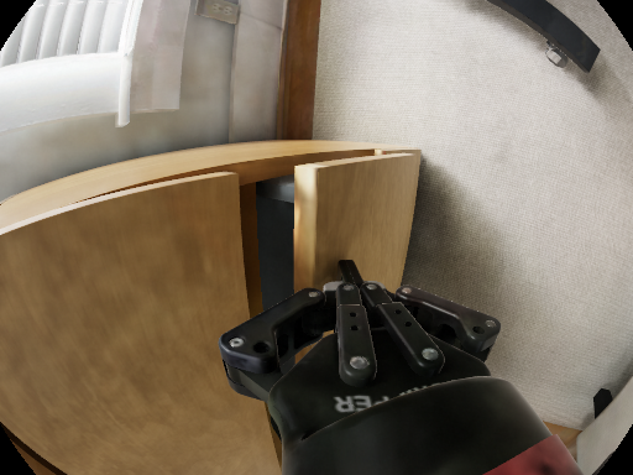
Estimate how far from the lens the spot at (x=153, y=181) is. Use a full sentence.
Along the camera's viewing axis, the spot at (x=153, y=181) is 0.124m out.
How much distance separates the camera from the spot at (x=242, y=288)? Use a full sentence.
The scene depth at the spot at (x=242, y=288) is 0.176m.
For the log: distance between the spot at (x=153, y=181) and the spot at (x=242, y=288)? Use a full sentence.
The distance from the spot at (x=153, y=181) to the spot at (x=242, y=288) is 0.097m.
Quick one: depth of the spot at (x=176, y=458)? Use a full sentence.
The camera sees the spot at (x=176, y=458) at a depth of 0.143m.
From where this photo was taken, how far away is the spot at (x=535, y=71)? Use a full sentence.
The camera sees the spot at (x=535, y=71) at a depth of 0.304m.
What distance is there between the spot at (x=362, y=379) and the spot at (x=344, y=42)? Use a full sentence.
The direct distance between the spot at (x=362, y=379) and the spot at (x=344, y=42) works out to 0.757m.
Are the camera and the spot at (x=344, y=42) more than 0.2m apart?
Yes
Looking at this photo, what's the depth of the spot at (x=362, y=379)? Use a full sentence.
The camera sees the spot at (x=362, y=379) at a depth of 0.068m.
